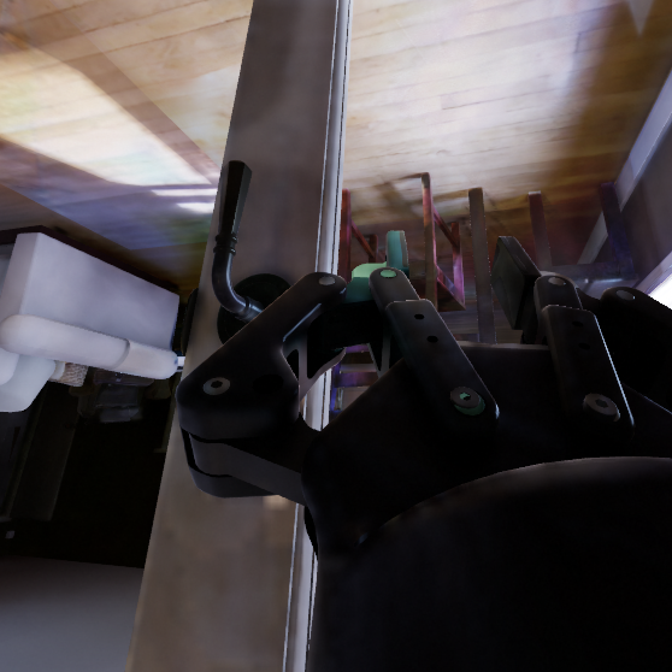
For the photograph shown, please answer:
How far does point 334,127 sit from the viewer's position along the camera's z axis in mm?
354

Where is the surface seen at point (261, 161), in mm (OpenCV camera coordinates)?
(-63, -169, 368)

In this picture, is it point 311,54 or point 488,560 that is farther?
point 311,54

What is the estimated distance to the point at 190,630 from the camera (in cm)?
30.3

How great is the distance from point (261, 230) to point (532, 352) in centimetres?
29.4

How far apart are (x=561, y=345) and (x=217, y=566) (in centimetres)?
28.2

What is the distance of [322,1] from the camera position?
39.0 cm

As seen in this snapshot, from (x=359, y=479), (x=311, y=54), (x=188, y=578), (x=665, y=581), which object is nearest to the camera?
(x=665, y=581)

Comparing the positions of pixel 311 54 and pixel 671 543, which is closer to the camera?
pixel 671 543

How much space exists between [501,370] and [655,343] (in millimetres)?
59

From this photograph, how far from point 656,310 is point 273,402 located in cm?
10.6

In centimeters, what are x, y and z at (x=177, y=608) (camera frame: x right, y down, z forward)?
(-9.2, 16.0, 30.9)

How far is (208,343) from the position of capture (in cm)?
34.5

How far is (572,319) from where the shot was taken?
9.9 cm

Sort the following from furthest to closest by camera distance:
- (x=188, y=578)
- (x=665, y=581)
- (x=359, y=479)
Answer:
(x=188, y=578)
(x=359, y=479)
(x=665, y=581)

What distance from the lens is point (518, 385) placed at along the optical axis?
87 millimetres

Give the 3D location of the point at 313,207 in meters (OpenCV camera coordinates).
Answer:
(-0.014, -0.116, 0.337)

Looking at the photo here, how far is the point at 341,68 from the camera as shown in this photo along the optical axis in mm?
370

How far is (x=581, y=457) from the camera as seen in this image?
0.237 feet

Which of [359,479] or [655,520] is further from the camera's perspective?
[359,479]

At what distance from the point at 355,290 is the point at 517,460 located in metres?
0.07

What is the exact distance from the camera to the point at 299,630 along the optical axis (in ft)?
0.93

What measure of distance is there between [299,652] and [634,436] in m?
0.27
